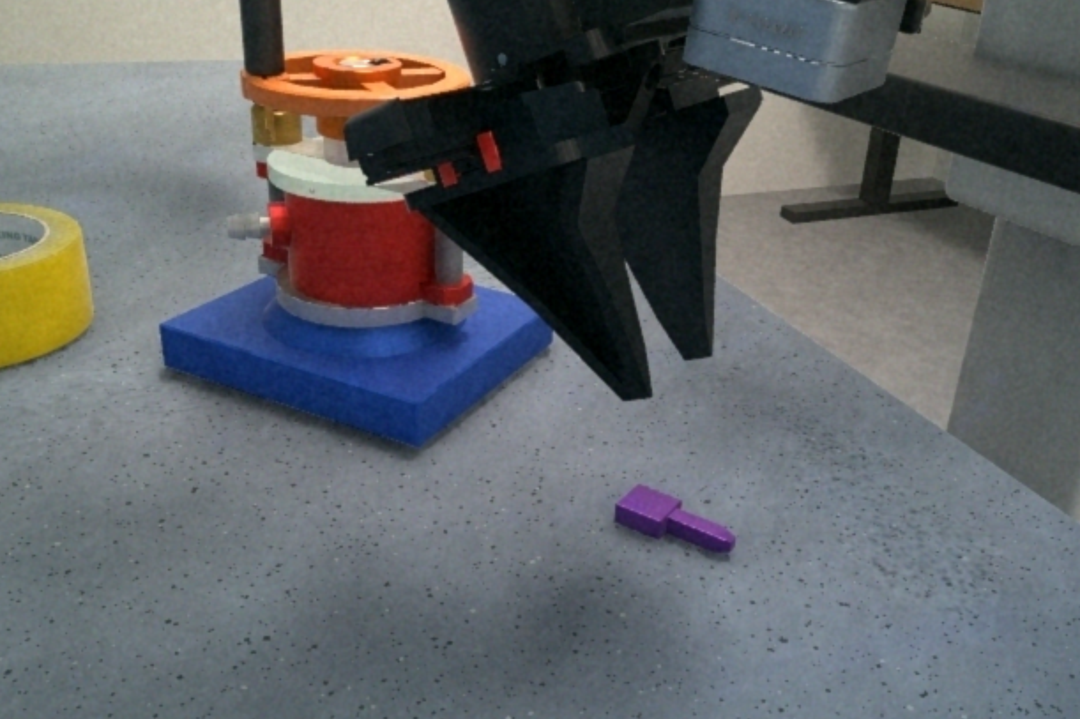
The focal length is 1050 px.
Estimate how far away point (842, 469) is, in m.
0.448
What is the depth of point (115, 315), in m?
0.535
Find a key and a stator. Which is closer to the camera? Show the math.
Key: pixel (640, 516), depth ≈ 39.1 cm
Stator: pixel (331, 251), depth ≈ 44.7 cm
Comparison: 39.1 < 44.7
Closer: key
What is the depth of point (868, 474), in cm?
44.6
